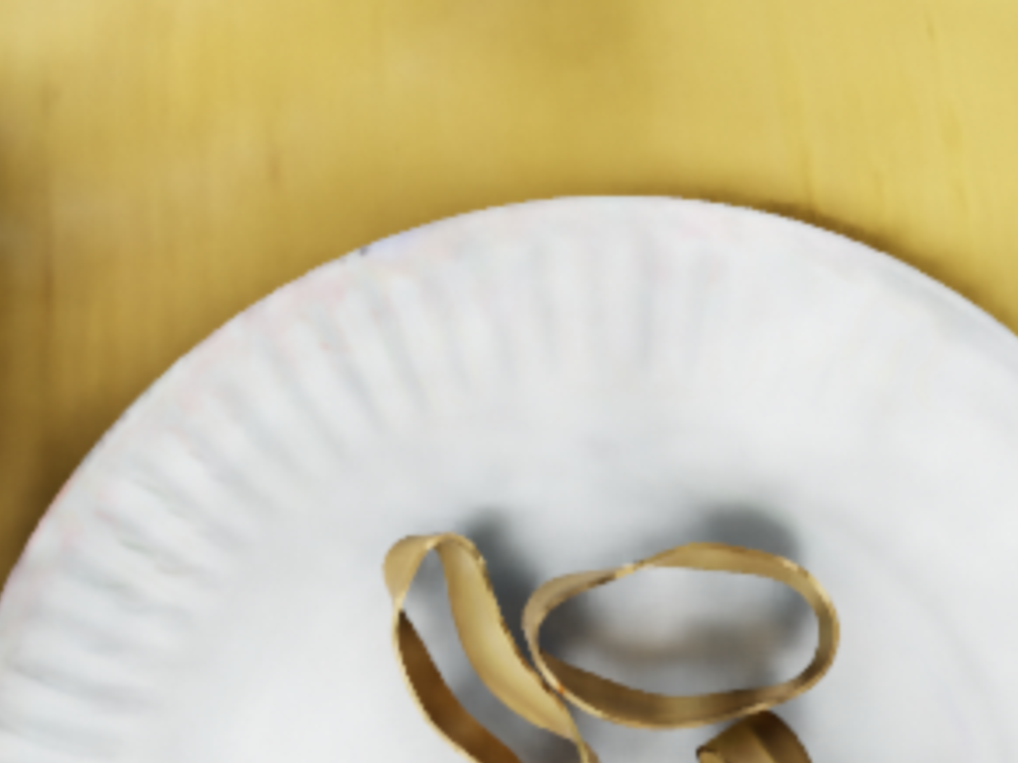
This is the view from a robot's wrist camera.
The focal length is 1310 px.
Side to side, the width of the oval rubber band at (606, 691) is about 0.028 metres.
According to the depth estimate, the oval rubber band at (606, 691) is 0.207 metres from the camera.
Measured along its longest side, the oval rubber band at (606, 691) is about 0.047 metres.
